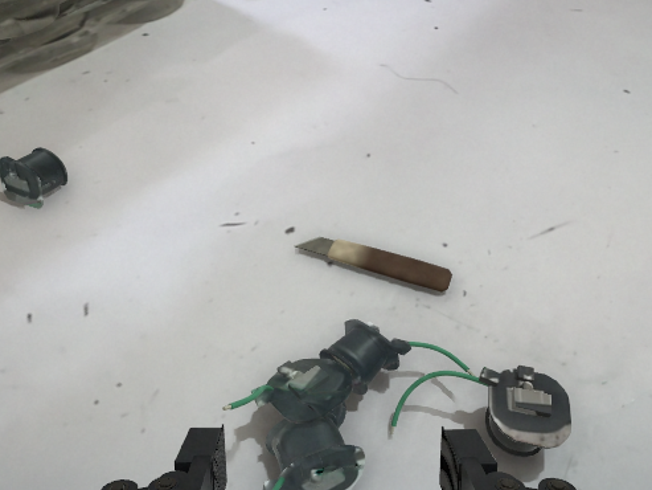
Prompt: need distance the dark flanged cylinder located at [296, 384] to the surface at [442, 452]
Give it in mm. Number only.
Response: 128

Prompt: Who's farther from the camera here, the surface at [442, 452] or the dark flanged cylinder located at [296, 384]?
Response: dark flanged cylinder located at [296, 384]

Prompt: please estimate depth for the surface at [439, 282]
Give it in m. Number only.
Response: 0.344

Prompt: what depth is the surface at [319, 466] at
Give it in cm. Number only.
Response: 24.0

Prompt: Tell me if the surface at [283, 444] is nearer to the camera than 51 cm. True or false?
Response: true

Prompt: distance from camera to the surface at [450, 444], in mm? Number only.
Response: 140

